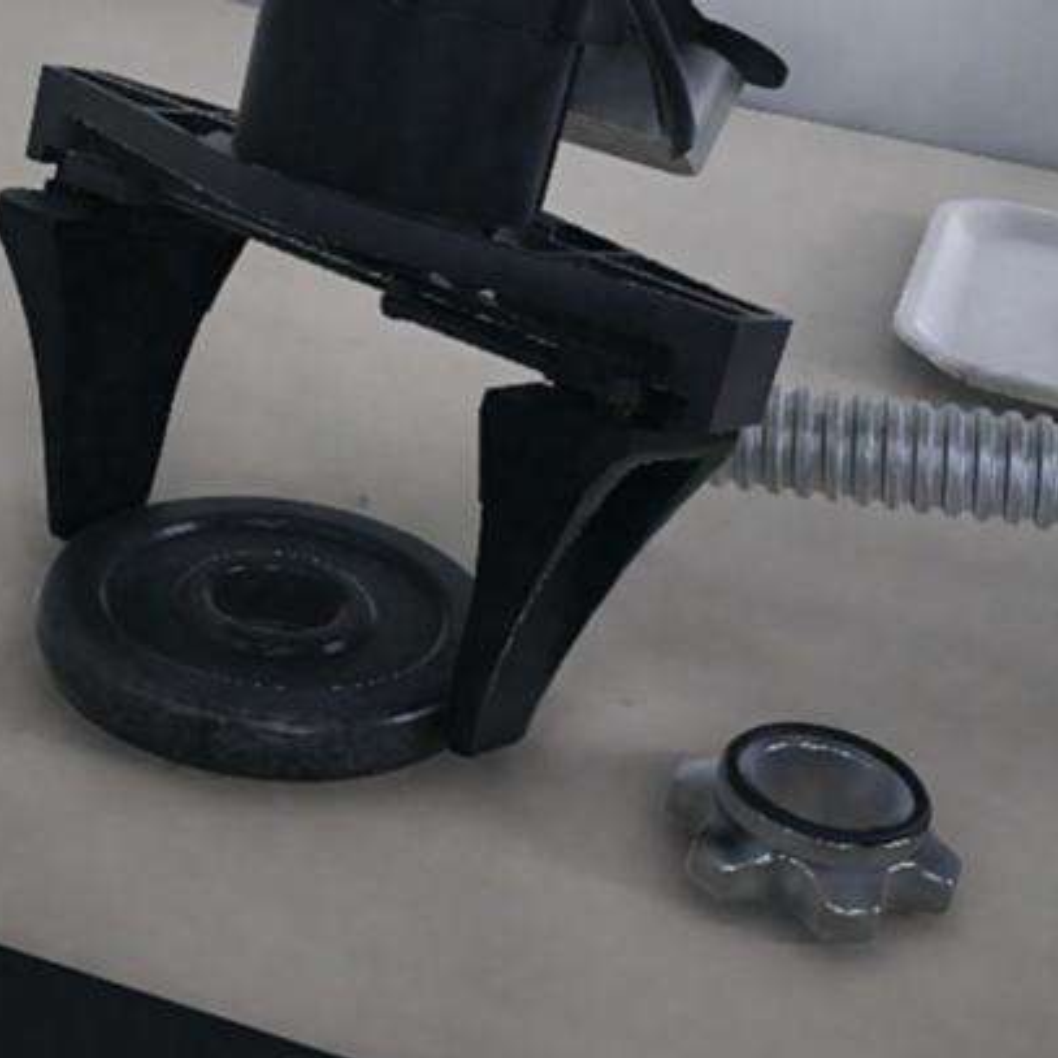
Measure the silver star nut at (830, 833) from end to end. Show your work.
Physical span ~ 5.2 cm
Endpoints: (676, 774), (958, 882)
Apparent span = sqrt((958 - 676)**2 + (882 - 774)**2) = 302 px
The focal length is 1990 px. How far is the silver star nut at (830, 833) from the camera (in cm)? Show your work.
Distance = focal length * physical span / apparent span = 1990 * 5.2 / 302 = 34.3 cm
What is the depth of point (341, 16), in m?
0.34
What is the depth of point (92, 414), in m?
0.41
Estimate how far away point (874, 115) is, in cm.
86.2
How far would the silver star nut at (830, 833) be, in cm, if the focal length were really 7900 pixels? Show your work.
Distance = focal length * physical span / apparent span = 7900 * 5.2 / 302 = 136.0 cm
